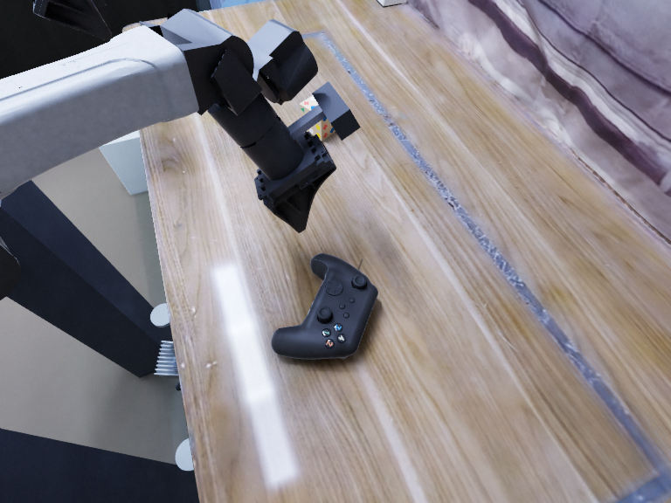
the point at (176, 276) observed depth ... 550mm
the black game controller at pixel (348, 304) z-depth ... 476mm
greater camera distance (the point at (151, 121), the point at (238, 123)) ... the point at (238, 123)
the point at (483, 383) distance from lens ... 466mm
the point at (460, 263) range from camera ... 563mm
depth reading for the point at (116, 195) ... 1790mm
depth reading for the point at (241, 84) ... 339mm
